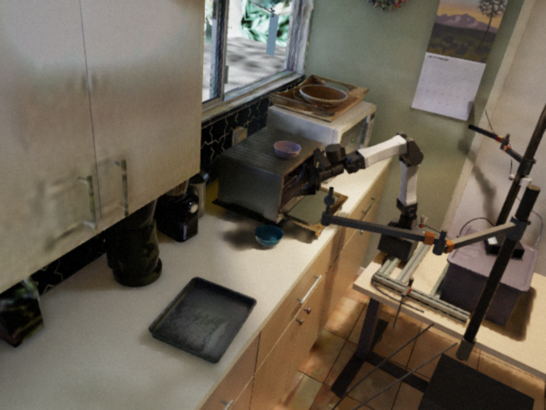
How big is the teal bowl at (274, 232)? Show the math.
True size ≈ 11.0 cm
Edge pixels: (255, 235), (283, 235)
Size in the image = 283 − 255 = 28 px
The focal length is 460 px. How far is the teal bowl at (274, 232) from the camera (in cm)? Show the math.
Distance from the camera = focal length × true size / size in the image = 460 × 11.0 / 28 = 180.7 cm
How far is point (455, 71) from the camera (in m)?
2.377
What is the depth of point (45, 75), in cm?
79.6
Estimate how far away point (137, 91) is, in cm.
101.5
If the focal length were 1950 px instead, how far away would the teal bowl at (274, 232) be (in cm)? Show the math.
Distance from the camera = focal length × true size / size in the image = 1950 × 11.0 / 28 = 766.1 cm
